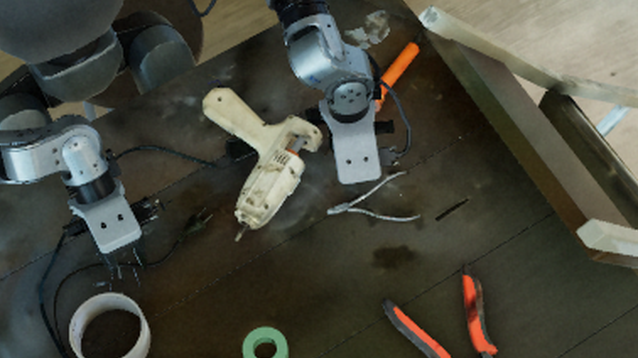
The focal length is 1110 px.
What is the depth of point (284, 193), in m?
1.37
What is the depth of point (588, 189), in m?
1.33
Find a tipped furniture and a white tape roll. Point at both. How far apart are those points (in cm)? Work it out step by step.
Tipped furniture: pixel (559, 152), depth ≈ 136.3 cm
White tape roll: pixel (88, 308), depth ≈ 129.7 cm
Offset across the image ≈ 59.5 cm
Depth offset = 136.3 - 129.7 = 6.6 cm
Straight-line distance = √(offset across the image² + depth offset²) = √(59.5² + 6.6²) = 59.9 cm
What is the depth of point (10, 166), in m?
1.21
